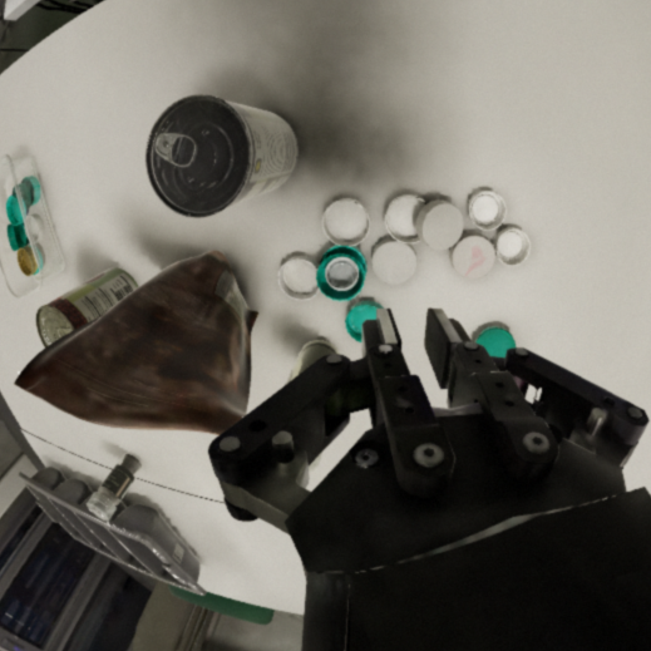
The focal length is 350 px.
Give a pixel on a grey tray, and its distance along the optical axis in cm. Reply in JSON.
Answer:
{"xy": [129, 536], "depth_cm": 54.6}

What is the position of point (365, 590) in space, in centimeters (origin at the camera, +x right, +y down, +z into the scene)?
(0.5, 3.7, 3.8)

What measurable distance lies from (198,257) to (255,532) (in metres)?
0.543

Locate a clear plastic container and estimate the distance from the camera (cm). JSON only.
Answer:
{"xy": [0, 181], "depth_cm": 32.0}

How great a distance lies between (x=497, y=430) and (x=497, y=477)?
0.48 inches

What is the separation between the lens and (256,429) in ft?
0.298

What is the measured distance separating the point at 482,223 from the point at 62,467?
106.6 centimetres

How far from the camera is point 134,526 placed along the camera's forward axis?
58.6cm

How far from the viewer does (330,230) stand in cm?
29.2

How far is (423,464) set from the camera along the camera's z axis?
0.064 metres

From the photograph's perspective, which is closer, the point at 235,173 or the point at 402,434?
the point at 402,434

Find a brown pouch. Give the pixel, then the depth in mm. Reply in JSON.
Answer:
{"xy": [172, 322], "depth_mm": 253}

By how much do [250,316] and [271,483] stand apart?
0.878 feet

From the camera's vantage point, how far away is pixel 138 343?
0.219 metres

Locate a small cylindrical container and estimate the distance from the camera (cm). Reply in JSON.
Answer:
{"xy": [128, 471], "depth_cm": 51.2}

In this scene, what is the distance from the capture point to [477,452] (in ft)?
0.250

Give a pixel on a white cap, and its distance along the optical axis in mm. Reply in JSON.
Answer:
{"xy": [350, 221], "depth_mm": 285}

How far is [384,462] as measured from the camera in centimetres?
7.7

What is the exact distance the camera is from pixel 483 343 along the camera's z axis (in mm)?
300

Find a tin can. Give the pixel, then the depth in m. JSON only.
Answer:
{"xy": [183, 162], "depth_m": 0.185}

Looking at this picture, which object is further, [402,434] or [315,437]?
[315,437]

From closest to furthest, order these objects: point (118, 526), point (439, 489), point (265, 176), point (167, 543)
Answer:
point (439, 489)
point (265, 176)
point (118, 526)
point (167, 543)

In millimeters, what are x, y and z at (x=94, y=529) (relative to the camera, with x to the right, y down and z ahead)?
(-584, 526, 645)
